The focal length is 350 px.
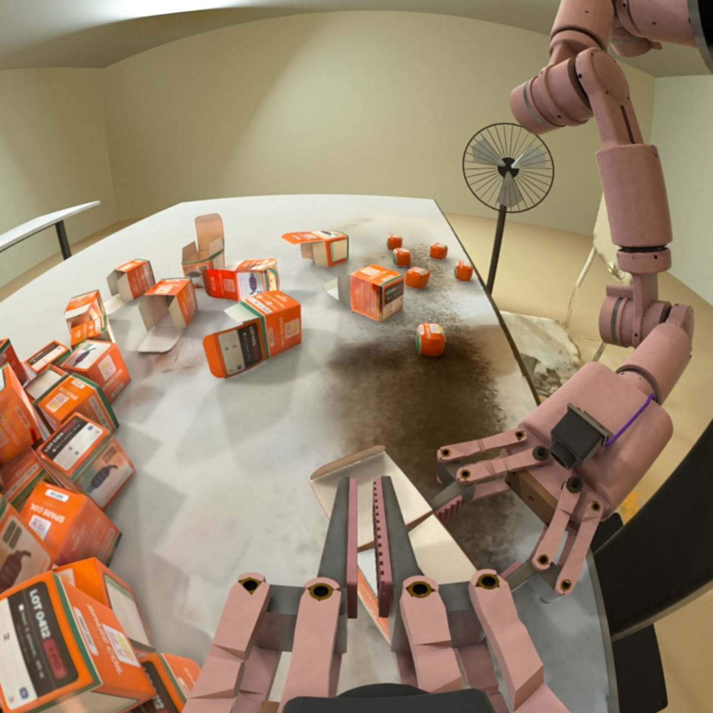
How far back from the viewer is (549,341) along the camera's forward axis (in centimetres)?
99.4

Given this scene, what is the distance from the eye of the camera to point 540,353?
94.0cm

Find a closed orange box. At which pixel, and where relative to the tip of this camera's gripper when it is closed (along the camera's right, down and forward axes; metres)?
(72,460), offset (-0.194, 0.010, 0.036)

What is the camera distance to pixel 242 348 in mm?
325

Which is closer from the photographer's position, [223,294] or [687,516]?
[687,516]

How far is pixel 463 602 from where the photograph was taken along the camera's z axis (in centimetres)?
7.2

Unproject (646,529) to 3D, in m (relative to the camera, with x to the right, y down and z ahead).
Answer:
(0.346, 0.207, 0.281)

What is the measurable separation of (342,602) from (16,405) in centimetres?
25.3

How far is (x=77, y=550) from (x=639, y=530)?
543 mm

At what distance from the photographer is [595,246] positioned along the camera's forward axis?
3.067 ft

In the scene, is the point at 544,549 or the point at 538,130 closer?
the point at 544,549

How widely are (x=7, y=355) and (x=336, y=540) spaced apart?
0.34 meters

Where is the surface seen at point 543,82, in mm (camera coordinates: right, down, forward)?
(186, -272, 238)

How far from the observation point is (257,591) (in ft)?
0.24

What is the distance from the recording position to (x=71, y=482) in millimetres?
169

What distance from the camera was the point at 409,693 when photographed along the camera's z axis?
0.097ft

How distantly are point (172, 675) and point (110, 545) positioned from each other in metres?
0.11

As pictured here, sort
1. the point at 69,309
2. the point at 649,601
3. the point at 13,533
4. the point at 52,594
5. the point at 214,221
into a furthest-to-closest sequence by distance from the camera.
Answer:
the point at 214,221 → the point at 69,309 → the point at 649,601 → the point at 13,533 → the point at 52,594
